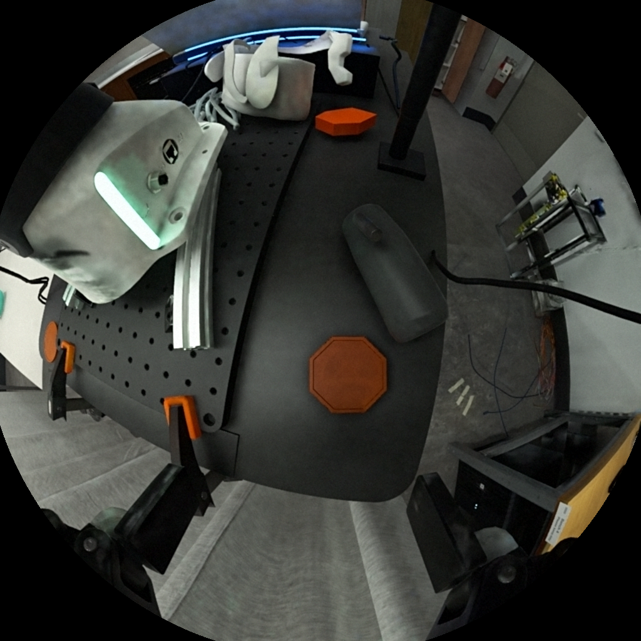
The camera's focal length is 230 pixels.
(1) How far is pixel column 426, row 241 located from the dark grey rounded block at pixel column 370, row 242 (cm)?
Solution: 9.1 centimeters
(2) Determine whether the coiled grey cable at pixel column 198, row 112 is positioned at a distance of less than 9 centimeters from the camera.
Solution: no
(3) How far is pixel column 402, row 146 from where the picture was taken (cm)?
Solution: 20.0 centimeters
